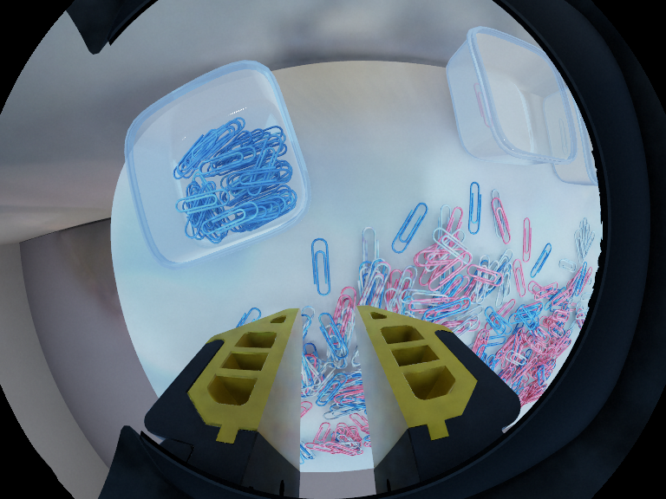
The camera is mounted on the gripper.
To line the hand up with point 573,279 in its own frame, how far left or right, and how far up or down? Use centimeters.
20.5 right and 1.9 down
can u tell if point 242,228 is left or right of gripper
left
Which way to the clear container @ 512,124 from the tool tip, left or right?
right
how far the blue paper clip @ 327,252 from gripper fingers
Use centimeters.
3.8
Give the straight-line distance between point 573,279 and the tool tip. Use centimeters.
20.7
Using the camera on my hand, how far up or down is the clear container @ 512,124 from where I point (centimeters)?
8.3 up
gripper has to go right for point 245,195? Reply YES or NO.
NO
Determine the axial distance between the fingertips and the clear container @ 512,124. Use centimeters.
7.0
